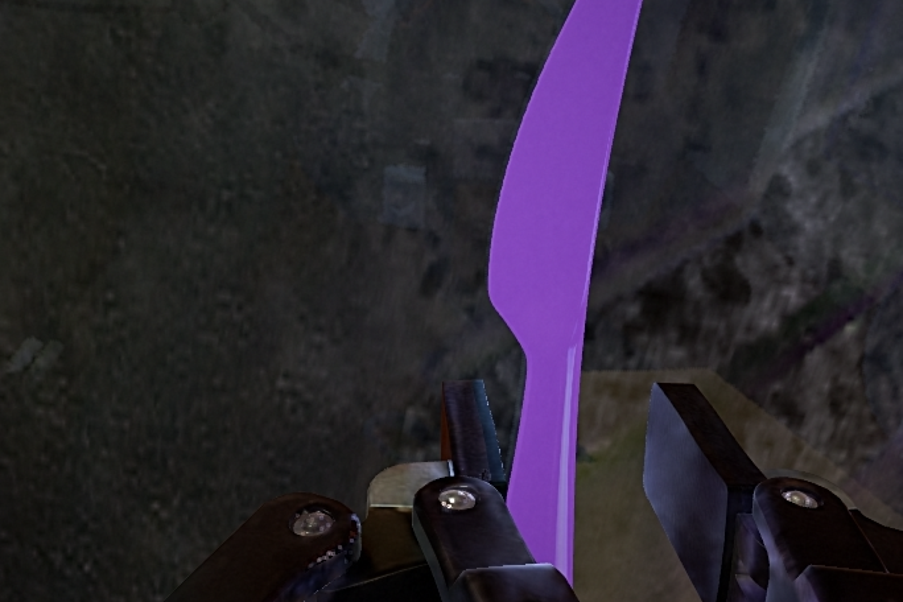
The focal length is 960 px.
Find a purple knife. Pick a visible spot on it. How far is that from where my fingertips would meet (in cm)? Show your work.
Where the fingertips would meet: pixel (559, 442), depth ≈ 16.9 cm
Purple knife: pixel (563, 131), depth ≈ 19.3 cm
Ahead = object depth − fingertip depth = 19.3 − 16.9 = 2.4 cm
Right of the fingertips ≈ 0.5 cm
Down from the fingertips ≈ -5.8 cm
Total distance = √(ahead² + right² + down²) = √(2.4² + 0.5² + (-5.8)²) = 6.3 cm
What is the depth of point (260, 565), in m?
0.107
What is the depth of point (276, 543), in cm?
11.2
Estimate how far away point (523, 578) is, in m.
0.098
